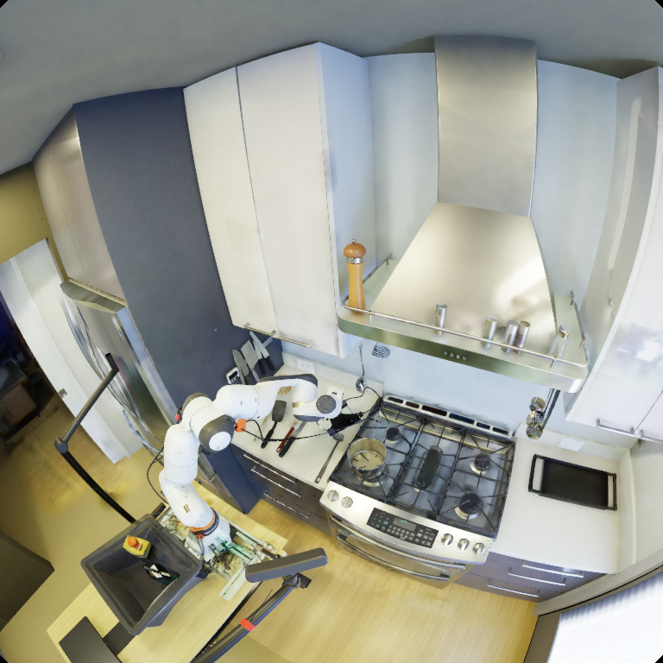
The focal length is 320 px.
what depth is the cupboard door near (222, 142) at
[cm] Roughly 96.4 cm
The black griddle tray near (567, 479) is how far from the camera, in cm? Roughly 111.5 cm
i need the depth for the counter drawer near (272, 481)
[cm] Roughly 158.3 cm
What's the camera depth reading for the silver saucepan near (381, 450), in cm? Roughly 135.4 cm
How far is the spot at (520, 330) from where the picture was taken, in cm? Roughly 70.7 cm
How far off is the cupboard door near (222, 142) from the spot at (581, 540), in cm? Roughly 217.4 cm
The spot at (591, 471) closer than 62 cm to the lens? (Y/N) N
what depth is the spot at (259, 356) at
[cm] Roughly 176.6 cm
